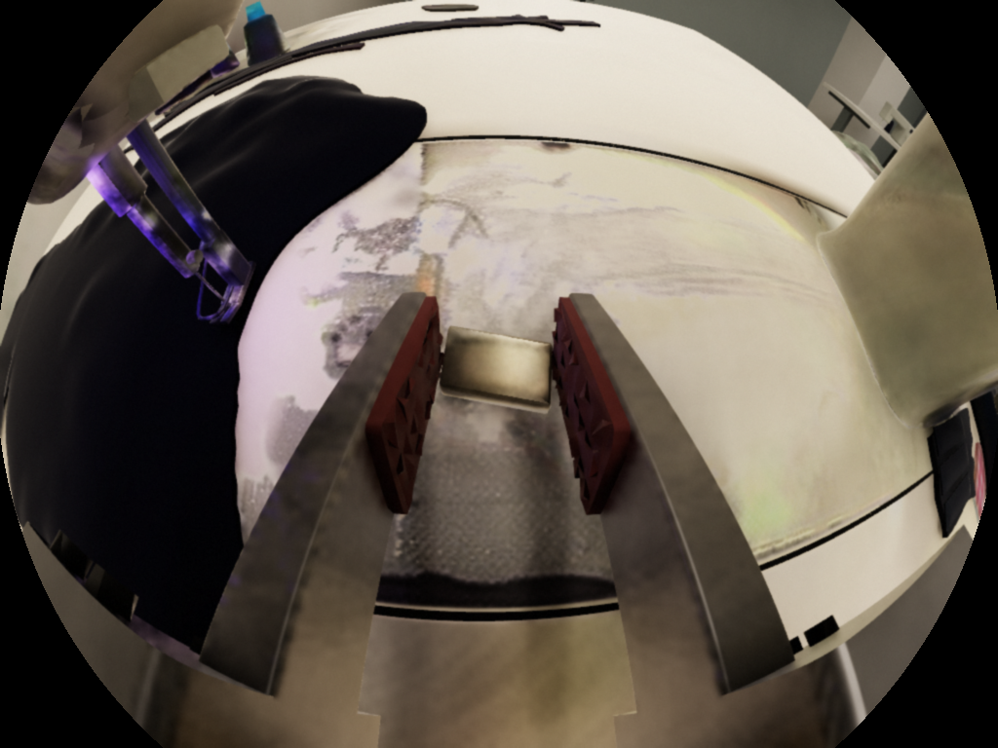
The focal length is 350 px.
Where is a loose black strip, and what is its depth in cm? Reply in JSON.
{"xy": [236, 84], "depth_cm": 23.2}
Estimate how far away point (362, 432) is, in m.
0.034
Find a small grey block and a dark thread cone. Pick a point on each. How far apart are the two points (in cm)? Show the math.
Small grey block: pixel (485, 376), depth ≈ 7.1 cm
Dark thread cone: pixel (272, 54), depth ≈ 27.0 cm
Offset in the image plane ≈ 57.3 cm
Depth offset = 27.0 − 7.1 = 19.9 cm
Straight-line distance = √(offset in the image plane² + depth offset²) = √(57.3² + 19.9²) = 60.7 cm
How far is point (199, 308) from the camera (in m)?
0.080
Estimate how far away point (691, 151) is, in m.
0.145
